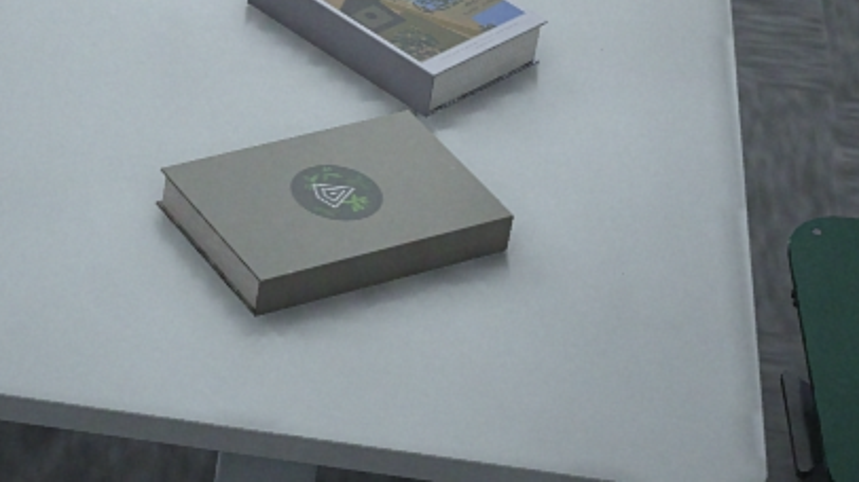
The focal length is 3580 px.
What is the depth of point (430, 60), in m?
3.072
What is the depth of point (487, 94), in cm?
312.2
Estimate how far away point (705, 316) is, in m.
2.892
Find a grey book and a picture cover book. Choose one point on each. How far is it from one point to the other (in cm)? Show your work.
Grey book: pixel (278, 201), depth: about 287.7 cm
Picture cover book: pixel (428, 66), depth: about 306.3 cm
Gap in the image plane: about 16.1 cm
Depth gap = 306.3 - 287.7 = 18.6 cm
Distance = sqrt(gap in the image plane^2 + depth gap^2) = sqrt(16.1^2 + 18.6^2) = 24.6 cm
